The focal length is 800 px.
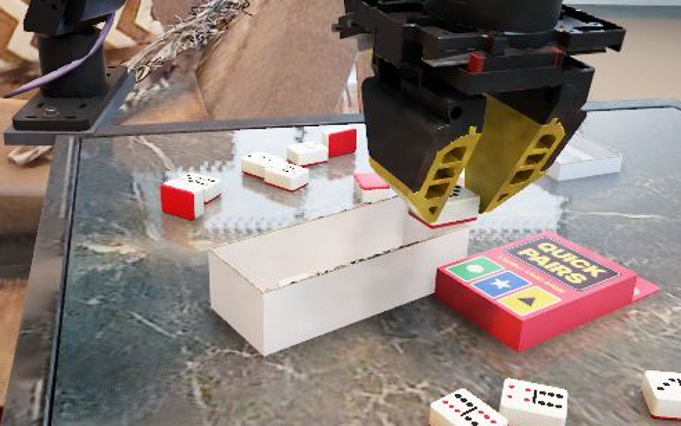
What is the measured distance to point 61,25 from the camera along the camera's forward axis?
733 millimetres

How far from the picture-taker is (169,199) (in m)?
0.560

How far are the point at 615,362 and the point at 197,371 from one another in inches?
8.49

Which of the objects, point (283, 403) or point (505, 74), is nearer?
point (505, 74)

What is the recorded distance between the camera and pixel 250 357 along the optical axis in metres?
0.412

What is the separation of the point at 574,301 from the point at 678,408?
3.24 inches

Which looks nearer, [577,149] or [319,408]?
[319,408]

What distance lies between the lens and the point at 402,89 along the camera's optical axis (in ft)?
1.151

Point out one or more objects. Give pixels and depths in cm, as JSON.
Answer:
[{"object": "white domino tile", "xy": [296, 181], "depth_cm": 60.8}, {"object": "red card pack", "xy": [519, 294], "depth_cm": 44.0}, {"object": "white storage box", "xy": [244, 279], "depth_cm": 41.1}]

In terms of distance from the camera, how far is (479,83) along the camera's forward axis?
1.043ft

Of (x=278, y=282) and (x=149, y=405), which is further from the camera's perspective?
(x=278, y=282)

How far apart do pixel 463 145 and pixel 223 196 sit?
11.65 inches

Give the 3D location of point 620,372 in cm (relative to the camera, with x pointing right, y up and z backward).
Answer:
(14.3, -8.2, -41.2)

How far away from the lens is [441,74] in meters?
0.329

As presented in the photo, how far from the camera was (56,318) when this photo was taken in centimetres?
44.0

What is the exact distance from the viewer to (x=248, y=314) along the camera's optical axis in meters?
0.416

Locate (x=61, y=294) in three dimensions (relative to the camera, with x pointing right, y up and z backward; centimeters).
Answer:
(-16.7, -4.9, -47.4)

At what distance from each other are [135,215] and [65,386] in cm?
19.8
